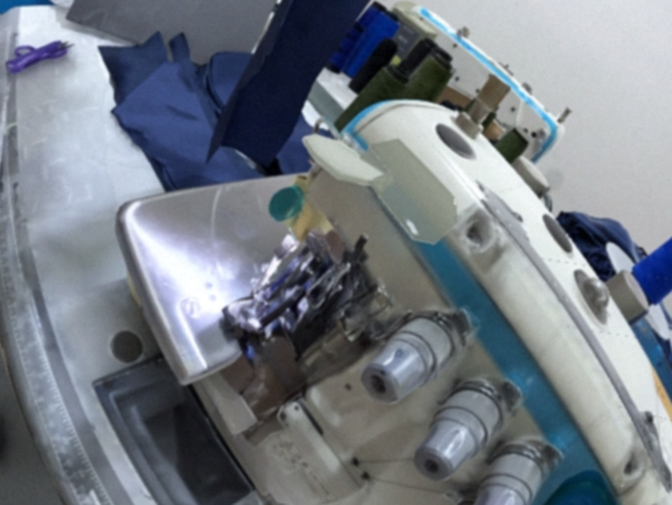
The distance between the lens and point <306, 230> is 6.8 inches.
In this image, point <286, 87> is behind point <193, 195> by roughly 3.0 inches.
From the camera's viewpoint, the closer of point <8, 477> and point <278, 424> is point <278, 424>.
